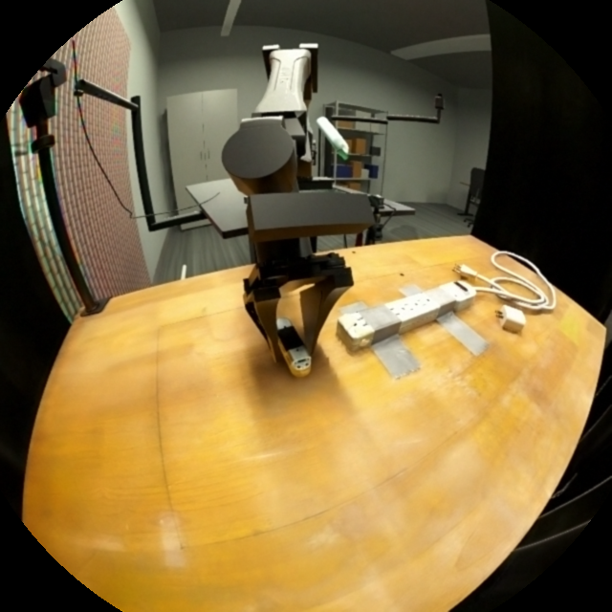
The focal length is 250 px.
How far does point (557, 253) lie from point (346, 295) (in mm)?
733

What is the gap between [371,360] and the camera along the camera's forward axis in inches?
11.51

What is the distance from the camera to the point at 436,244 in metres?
0.633

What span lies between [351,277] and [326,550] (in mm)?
237

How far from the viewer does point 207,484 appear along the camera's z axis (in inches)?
6.55

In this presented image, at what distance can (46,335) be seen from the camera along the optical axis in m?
0.270

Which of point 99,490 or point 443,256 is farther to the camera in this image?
point 443,256

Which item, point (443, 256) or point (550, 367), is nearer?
point (550, 367)

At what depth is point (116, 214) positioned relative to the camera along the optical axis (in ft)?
3.038

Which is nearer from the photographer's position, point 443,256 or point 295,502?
point 295,502

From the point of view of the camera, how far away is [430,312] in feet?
1.097

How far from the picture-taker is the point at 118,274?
92.1cm

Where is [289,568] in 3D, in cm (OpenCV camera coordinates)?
(-1.3, 20.1, 11.0)

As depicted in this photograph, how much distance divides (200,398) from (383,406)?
20.1 centimetres

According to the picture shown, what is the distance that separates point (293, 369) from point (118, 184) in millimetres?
1400

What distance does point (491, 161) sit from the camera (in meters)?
0.577

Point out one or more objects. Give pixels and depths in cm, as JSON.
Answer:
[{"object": "duct tape", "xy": [387, 333], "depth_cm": 31.1}, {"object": "white power strip", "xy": [423, 311], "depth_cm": 32.9}, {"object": "white charging adapter", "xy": [510, 320], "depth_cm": 31.9}]

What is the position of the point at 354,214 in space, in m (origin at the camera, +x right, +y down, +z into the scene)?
(0.035, -0.066, 0.167)
